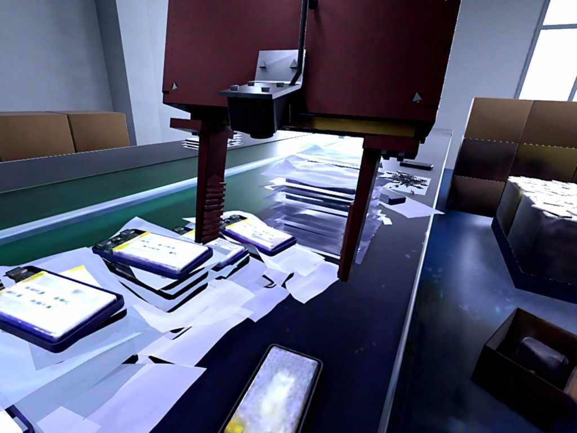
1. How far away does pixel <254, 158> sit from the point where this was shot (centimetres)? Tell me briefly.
Roughly 143.9 centimeters from the viewpoint.
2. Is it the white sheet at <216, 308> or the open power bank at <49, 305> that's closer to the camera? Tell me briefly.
It looks like the open power bank is nearer.
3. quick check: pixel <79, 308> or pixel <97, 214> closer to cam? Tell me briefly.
I'd say pixel <79, 308>.
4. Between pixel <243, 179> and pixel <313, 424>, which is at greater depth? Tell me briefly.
It's pixel <243, 179>.
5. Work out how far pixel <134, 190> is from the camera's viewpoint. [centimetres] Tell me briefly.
Roughly 89.3 centimeters.
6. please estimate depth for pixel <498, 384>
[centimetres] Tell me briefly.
Pixel <498, 384> sits about 106.6 centimeters away.
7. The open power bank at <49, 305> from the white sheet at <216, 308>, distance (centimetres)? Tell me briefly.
roughly 15.0 centimeters
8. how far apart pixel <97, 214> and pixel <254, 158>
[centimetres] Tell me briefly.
Approximately 84.2 centimeters.
